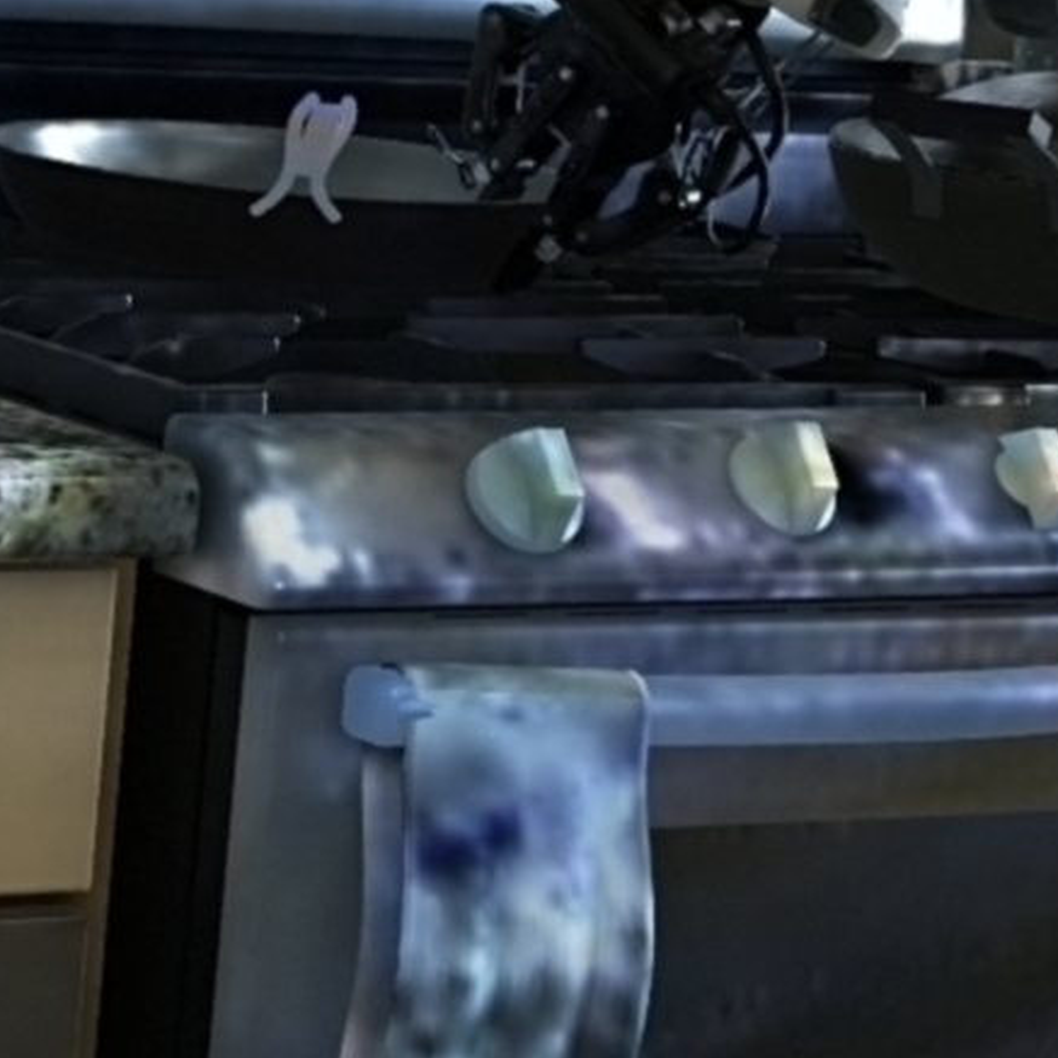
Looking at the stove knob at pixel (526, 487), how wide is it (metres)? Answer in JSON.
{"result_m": 0.04}
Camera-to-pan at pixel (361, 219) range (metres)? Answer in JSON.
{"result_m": 2.67}
